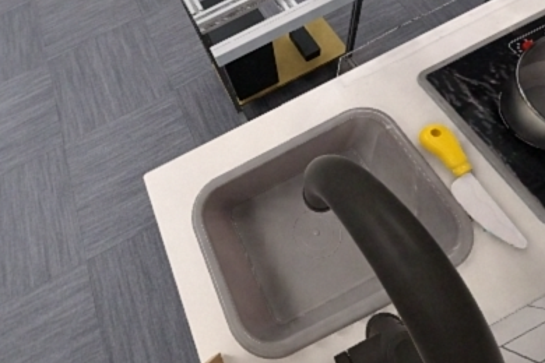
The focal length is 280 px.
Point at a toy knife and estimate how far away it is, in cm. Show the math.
Pixel: (481, 208)
Edges: (457, 200), (480, 184)
Apparent span = √((480 − 457)² + (200 − 184)²) = 28 px
Actual span ≈ 2.7 cm
Distance from the camera = focal length × actual span / apparent span = 280 × 2.7 / 28 = 27.0 cm
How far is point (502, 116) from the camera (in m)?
0.290
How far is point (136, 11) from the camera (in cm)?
138.7
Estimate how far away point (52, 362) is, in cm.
87.3
